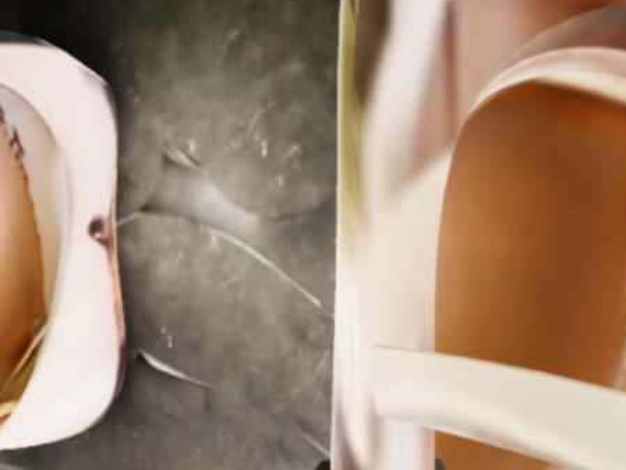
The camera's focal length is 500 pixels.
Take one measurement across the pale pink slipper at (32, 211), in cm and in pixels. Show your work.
Physical size ~ 18.5 cm
Opposite edges: (32, 36), (32, 446)
Size in the image = 446 - 36 = 410 px
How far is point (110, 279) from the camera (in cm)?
25.3
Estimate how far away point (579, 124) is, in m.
0.110
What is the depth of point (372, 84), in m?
0.079
